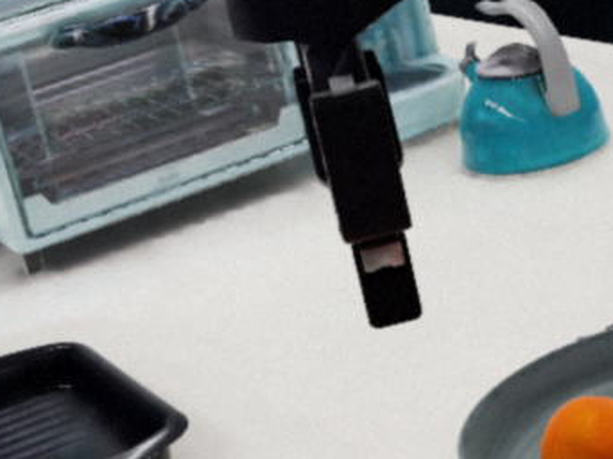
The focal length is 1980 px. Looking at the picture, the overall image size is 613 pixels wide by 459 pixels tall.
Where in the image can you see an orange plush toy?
(608, 449)

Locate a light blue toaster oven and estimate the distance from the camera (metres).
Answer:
[81, 60], 1.565 metres

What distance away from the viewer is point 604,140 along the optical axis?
1579 mm

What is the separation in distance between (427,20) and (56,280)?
44.0 cm

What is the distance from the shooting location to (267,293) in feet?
4.735

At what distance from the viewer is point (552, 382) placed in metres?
1.119

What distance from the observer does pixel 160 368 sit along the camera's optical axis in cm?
135.2

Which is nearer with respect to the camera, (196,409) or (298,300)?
(196,409)

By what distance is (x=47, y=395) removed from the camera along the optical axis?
1.348 metres

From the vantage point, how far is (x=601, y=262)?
1344mm

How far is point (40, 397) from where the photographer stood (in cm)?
134.8

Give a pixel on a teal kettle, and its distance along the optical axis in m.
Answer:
(531,140), 1.551 m

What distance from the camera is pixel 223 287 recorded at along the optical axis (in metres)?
1.477

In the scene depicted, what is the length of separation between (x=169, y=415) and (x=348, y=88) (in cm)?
49.5

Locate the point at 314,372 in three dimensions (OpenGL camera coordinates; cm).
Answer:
(0.5, -9.2, -128.1)

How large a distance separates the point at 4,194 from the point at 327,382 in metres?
0.410

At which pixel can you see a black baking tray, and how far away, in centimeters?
(65, 407), 131.9 centimeters

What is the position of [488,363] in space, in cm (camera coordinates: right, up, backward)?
(11.3, -8.3, -122.8)

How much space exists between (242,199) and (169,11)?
19.6cm
